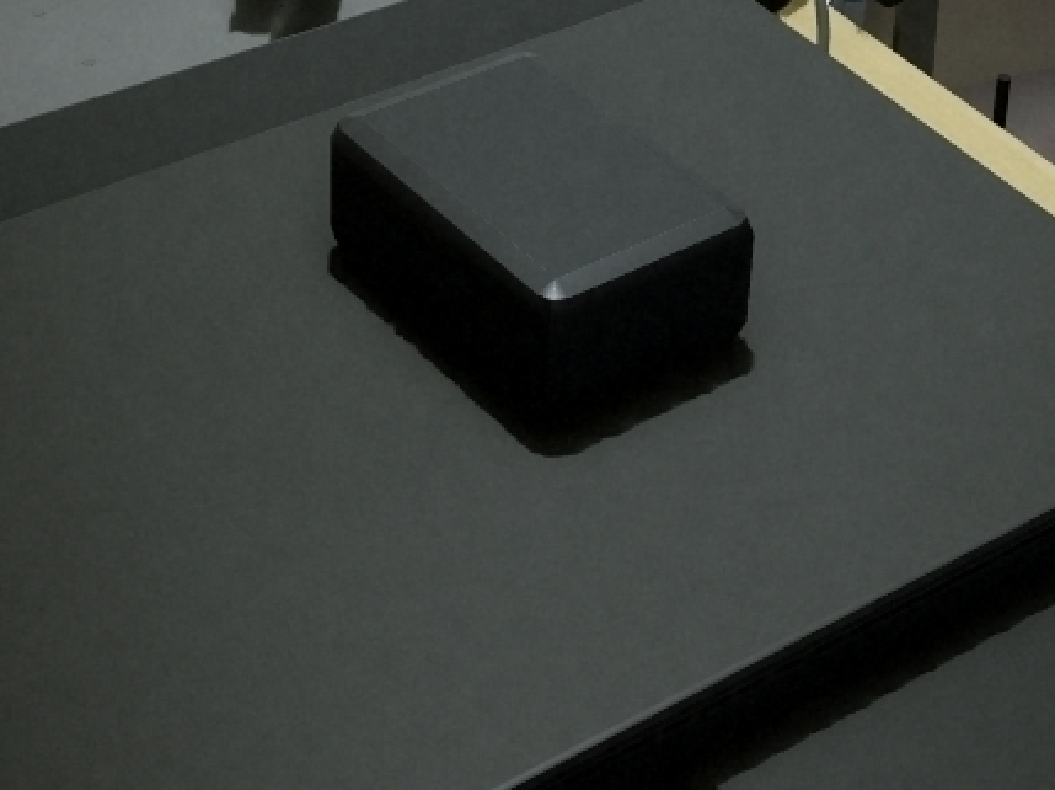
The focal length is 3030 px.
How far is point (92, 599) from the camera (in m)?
0.719
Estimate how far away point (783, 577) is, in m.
0.748
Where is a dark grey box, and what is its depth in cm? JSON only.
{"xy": [529, 276], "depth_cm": 77.0}
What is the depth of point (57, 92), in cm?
108.1
